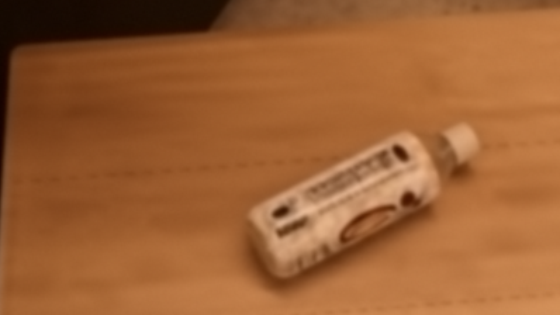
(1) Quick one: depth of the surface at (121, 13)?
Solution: 156.1 cm
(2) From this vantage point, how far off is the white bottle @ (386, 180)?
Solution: 107.5 cm
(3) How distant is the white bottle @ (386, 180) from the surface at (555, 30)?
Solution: 27.0 cm
